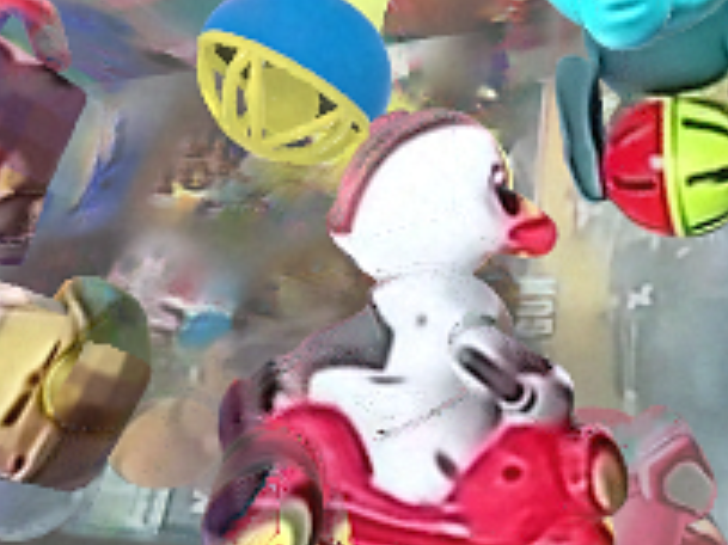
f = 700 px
Prompt: Find the real distance, not the image one, between the blocky toy near (x=48, y=378) and the red white toy near (x=442, y=406).
(A) 5 inches
(B) 3 inches
(C) 1 inch
(D) 11 inches
Response: A

Prompt: Please report how much more distance separates the camera from the blocky toy near (x=48, y=378) than from the red white toy near (x=442, y=406). In inches, please. A rough figure will do.
Response: 3 inches

Prompt: Which is further off, the point at (x=532, y=421) or the point at (x=303, y=12)?
(A) the point at (x=303, y=12)
(B) the point at (x=532, y=421)
Response: A

